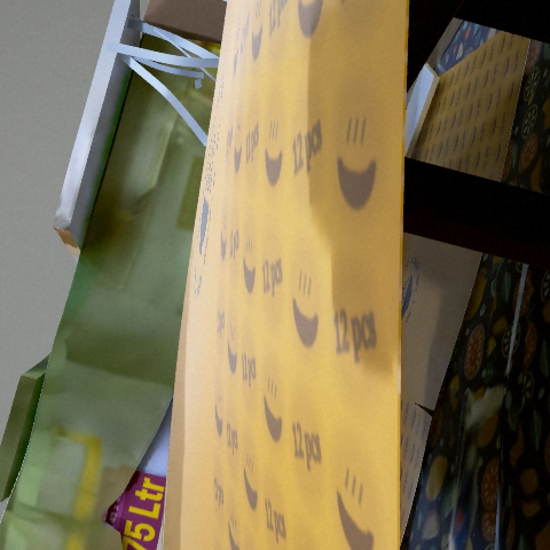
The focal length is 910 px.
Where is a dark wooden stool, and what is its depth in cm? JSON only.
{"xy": [509, 217], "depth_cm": 53.9}
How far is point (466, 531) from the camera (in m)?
0.699
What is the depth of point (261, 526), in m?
0.232
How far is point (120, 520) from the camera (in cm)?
125.7
